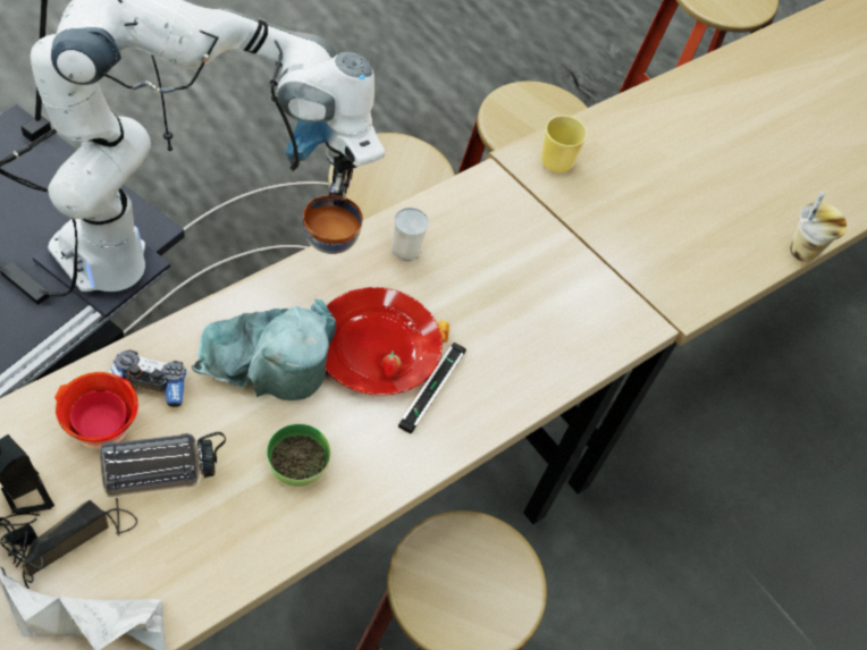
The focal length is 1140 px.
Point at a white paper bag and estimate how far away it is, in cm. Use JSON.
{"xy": [101, 630], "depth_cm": 186.9}
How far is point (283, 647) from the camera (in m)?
2.933
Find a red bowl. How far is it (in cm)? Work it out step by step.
Location: (68, 399)
Edge pixels: (59, 423), (137, 395)
Apparent span = √((137 − 59)² + (423 − 395)²) = 83 px
True span ≈ 14.6 cm
Distance from the camera = focal length × true span / apparent span = 1140 × 14.6 / 83 = 200.5 cm
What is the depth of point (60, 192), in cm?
220.9
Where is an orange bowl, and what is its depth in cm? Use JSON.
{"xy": [339, 222], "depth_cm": 233.3}
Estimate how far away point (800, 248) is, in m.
2.559
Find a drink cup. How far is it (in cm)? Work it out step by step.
Location: (809, 244)
Edge pixels: (789, 255), (836, 208)
Apparent span = √((836 − 789)² + (255 − 208)²) = 66 px
True span ≈ 14.4 cm
Distance from the camera = focal length × true span / apparent span = 1140 × 14.4 / 66 = 248.7 cm
